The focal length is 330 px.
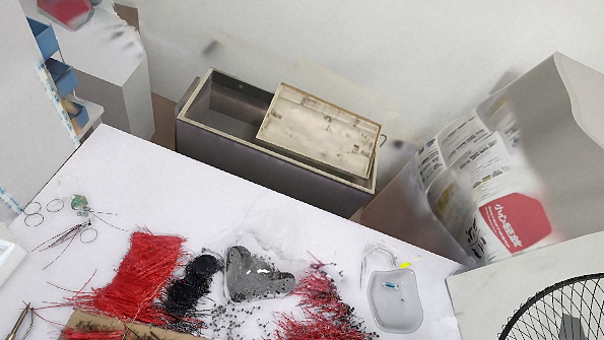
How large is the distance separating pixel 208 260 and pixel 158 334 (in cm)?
17.7

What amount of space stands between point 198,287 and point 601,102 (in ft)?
3.901

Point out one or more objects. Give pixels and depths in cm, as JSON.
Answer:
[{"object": "wooden tray", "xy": [308, 127], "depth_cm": 122.1}, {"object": "translucent grey tray", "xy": [386, 315], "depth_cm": 83.4}]

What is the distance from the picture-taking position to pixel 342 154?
1219mm

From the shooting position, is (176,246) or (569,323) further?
(176,246)

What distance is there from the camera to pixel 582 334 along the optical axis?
1.616 ft

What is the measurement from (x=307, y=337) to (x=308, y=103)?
81.7cm

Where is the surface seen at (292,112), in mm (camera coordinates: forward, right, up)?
(1224, -32, 214)

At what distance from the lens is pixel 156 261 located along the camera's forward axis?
734 mm

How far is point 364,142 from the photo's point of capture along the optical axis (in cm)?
126.2

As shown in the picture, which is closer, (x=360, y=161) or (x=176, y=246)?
(x=176, y=246)

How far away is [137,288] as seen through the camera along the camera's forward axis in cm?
69.6

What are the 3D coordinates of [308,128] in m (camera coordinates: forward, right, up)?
(1.219, 0.025, 0.154)

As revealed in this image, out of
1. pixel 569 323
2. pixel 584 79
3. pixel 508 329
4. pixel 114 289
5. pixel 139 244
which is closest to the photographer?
pixel 569 323

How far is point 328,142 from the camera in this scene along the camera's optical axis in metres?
1.221

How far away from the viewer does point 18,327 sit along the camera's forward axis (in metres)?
0.609

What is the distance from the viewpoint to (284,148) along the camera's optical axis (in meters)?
1.151

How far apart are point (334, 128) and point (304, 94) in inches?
6.67
